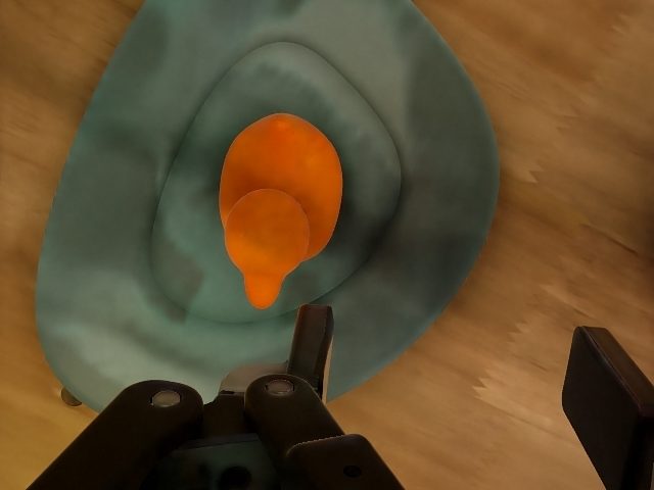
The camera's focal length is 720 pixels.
Can I get the width of the orange duck toy at 265,165?
Around 36 millimeters across.
